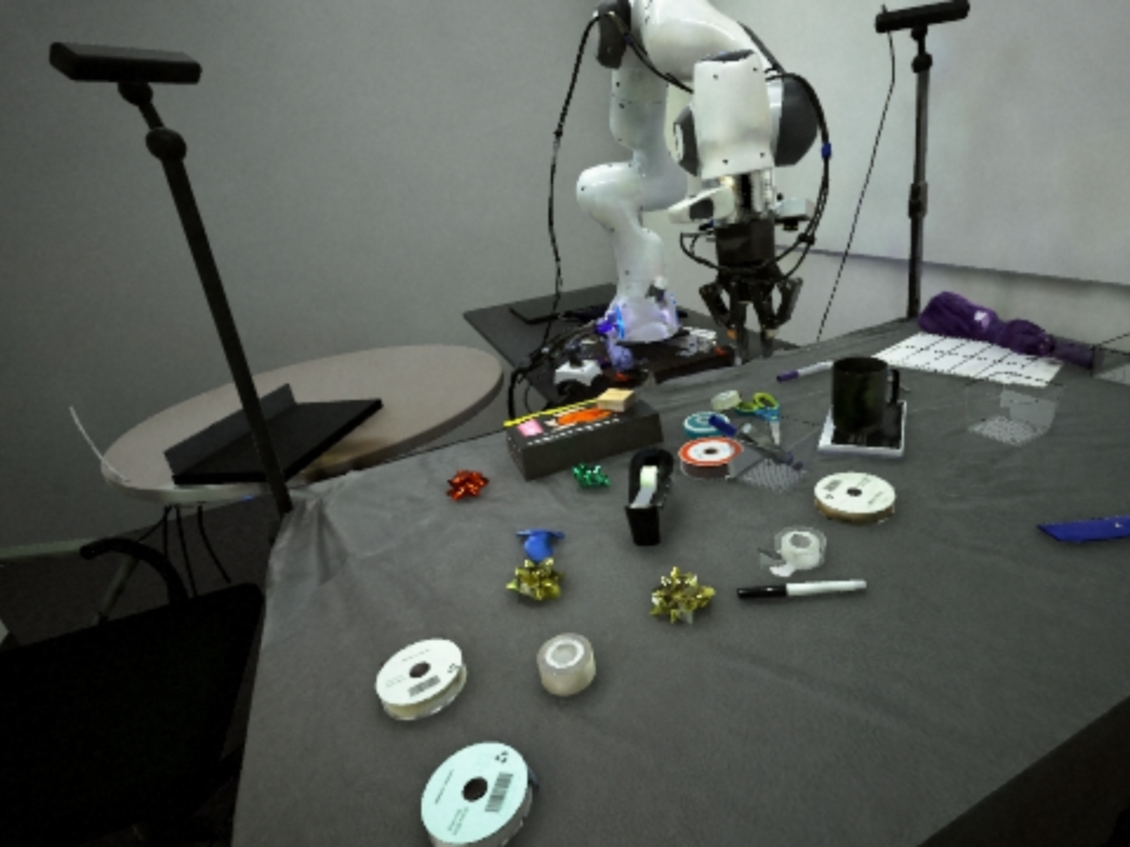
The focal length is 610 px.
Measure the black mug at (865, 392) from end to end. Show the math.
Real size ≈ 12.9 cm
Opposite edges: (865, 357), (865, 435)
Size in the image = 435 − 357 = 78 px
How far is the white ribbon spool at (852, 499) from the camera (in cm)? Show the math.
Real size ≈ 9.8 cm
Opposite edges: (815, 499), (894, 499)
Size in the image = 894 − 815 = 79 px
Depth = focal length × real size / size in the image = 610 × 9.8 / 79 = 75.7 cm
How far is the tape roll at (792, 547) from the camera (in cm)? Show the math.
Real size ≈ 7.5 cm
Opposite edges: (758, 552), (825, 552)
Size in the image = 825 − 758 = 67 px
Depth = focal length × real size / size in the image = 610 × 7.5 / 67 = 68.3 cm
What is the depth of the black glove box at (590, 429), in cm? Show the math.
Real size ≈ 26.0 cm
Opposite edges: (508, 454), (656, 411)
Size in the image = √((656 − 508)² + (454 − 411)²) = 154 px
Depth = focal length × real size / size in the image = 610 × 26.0 / 154 = 103.0 cm
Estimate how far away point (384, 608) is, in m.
0.72
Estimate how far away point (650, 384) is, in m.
1.27
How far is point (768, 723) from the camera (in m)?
0.52
